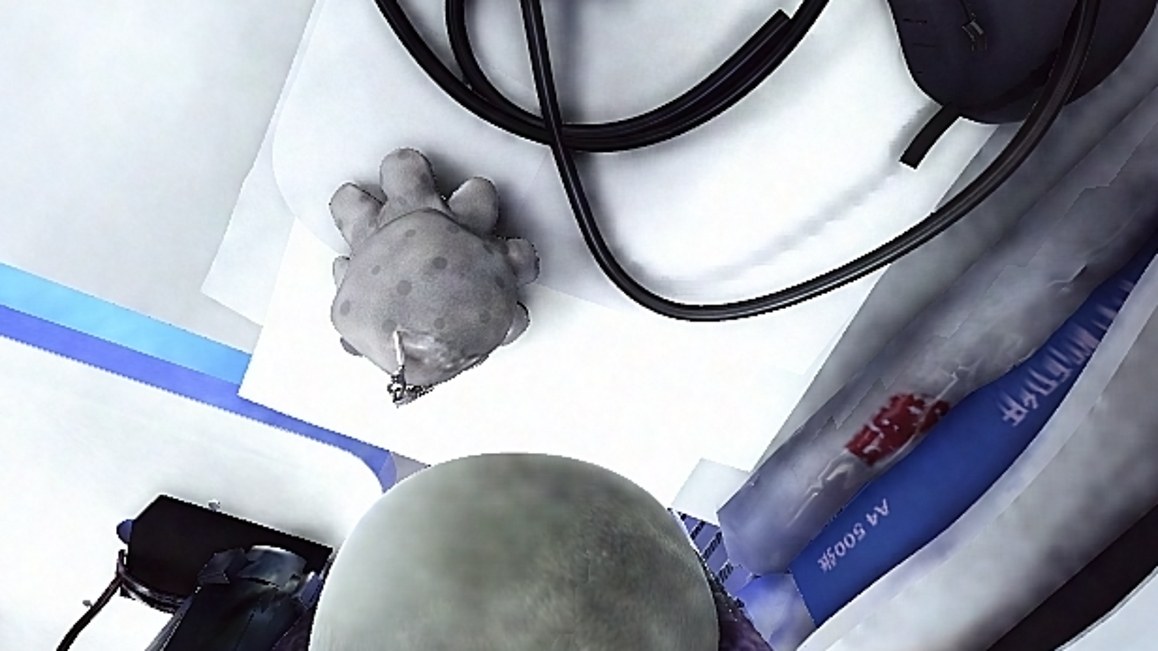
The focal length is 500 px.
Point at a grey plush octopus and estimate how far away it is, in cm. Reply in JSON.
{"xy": [414, 266], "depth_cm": 15.3}
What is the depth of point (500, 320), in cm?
16.3
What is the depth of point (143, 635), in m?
0.281
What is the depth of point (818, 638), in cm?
18.9
